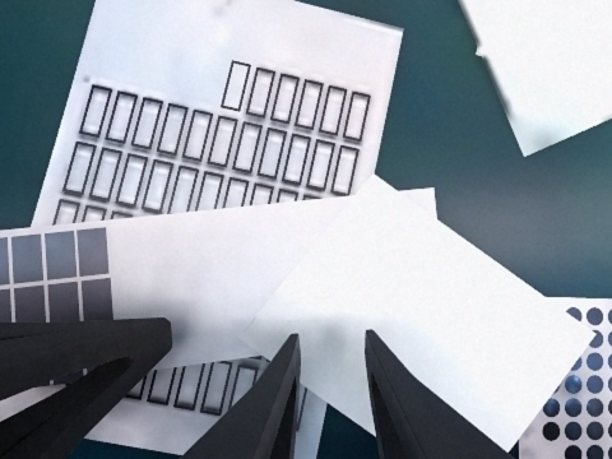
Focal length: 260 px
Nearer to camera: the surface at [500, 100], or the surface at [22, 298]? the surface at [500, 100]
Let me know the depth of the surface at [574, 70]. Use centimetres. Roughly is fine. Say it as you would aloud. thirteen centimetres
Work out how far the surface at [500, 100] is from the grey rectangular label at [93, 242]. Use centimetres. Roughly is fine. Say it as you would aloud. twenty-three centimetres
What's the z-distance of the surface at [263, 288] from the camera? Use centimetres. Roughly is fine. Say it as you would aloud. fourteen centimetres
At what distance from the camera does the grey rectangular label at [93, 242] appear? Use centimetres. Roughly is fine. Say it as you would aloud. fifteen centimetres
Find the distance between the surface at [194, 130] and the camera. Use centimetres. Roughly is fine. Say it as you would aloud. fifteen centimetres
Range to the surface at [607, 304]? Use centimetres. Roughly is fine. Say it as you would aloud. twelve centimetres
How far back from the lens is the surface at [513, 143]? Use centimetres. Roughly is fine. Say it as you would aloud. thirteen centimetres
